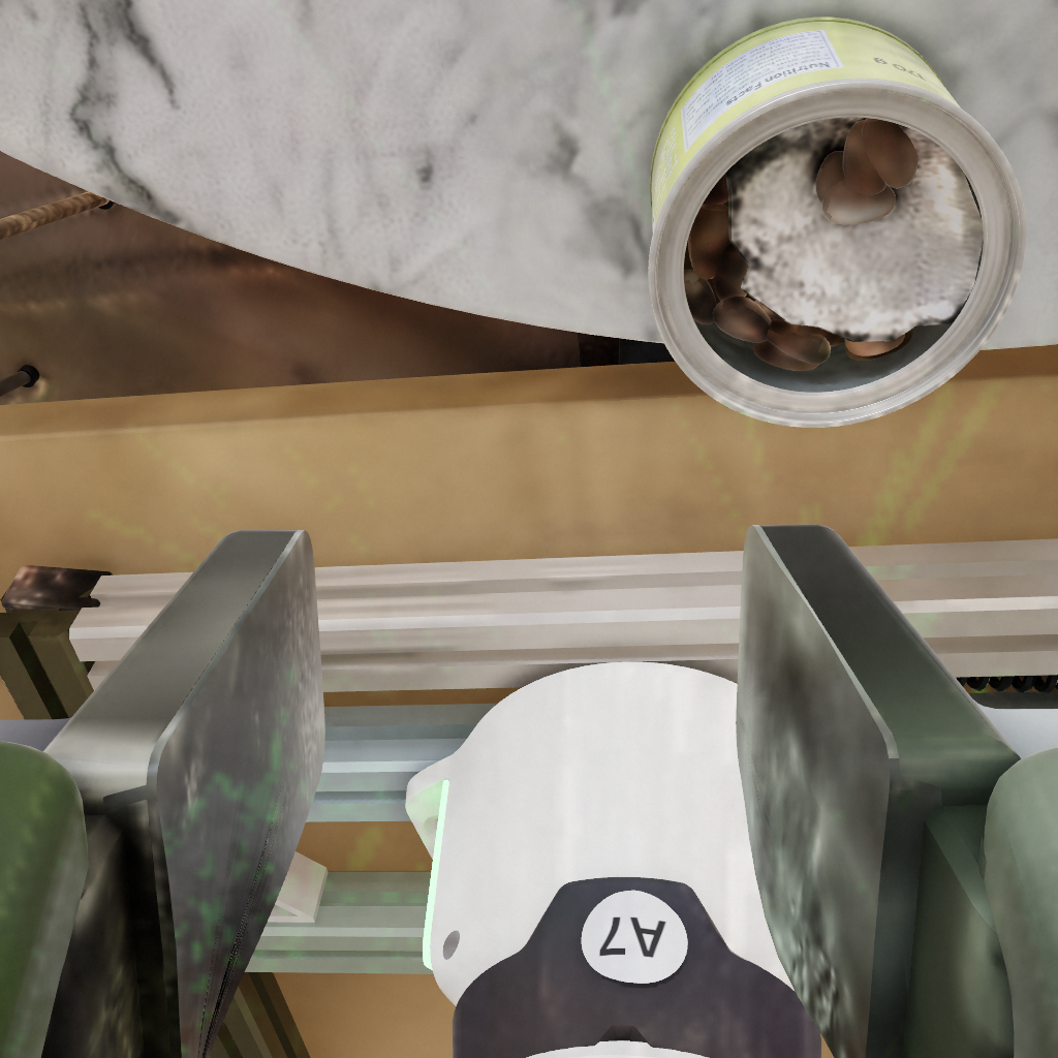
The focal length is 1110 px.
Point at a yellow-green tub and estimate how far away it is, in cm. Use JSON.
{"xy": [759, 106], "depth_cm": 23.9}
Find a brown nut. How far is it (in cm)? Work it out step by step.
Position in the image: (743, 320)
Edge pixels: (713, 308), (769, 327)
Span in the image = √((769 − 713)² + (327 − 308)²) = 59 px
Physical span ≈ 1.6 cm
Distance from the camera = focal length × physical span / span in the image = 1110 × 1.6 / 59 = 30.1 cm
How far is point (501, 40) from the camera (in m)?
0.294
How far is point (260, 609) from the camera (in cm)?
7.2
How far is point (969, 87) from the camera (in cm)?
29.2
